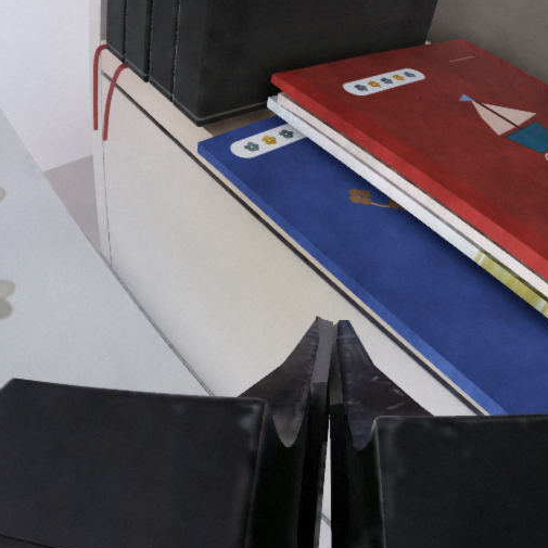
Camera-to-red storybook at 536,154 range? Answer: Depth: 222 millimetres.
What's the camera depth reading for the surface at 342,534? Answer: Maybe 87 millimetres.
Report the point-to-point distance between the surface at 339,233 and the red storybook at 536,154. Answer: My estimate is 102 millimetres.
the surface at 511,267 vs the surface at 120,511, which is further away Answer: I'd go with the surface at 511,267.
Find the depth of the surface at 232,295. Answer: About 290 millimetres from the camera.
Measured from the camera, is the surface at 523,13 farther than the surface at 90,284? Answer: no
Let me know the depth of the surface at 339,233. Answer: About 196 millimetres.
